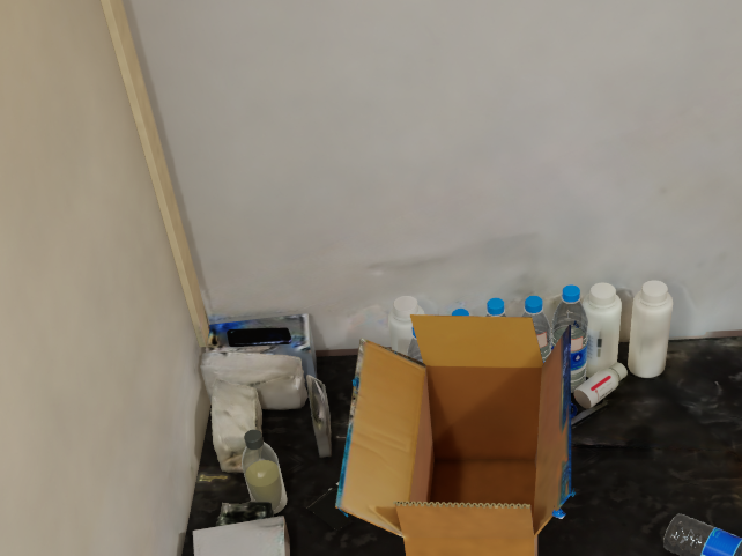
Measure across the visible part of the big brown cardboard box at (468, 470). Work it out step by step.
Real size ~ 32.1 cm
Endpoints: (342, 466), (570, 475)
Apparent size = sqrt((570 - 342)**2 + (475 - 466)**2) = 228 px
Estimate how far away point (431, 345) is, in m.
1.79
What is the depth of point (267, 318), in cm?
212.7
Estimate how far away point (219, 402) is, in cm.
199.2
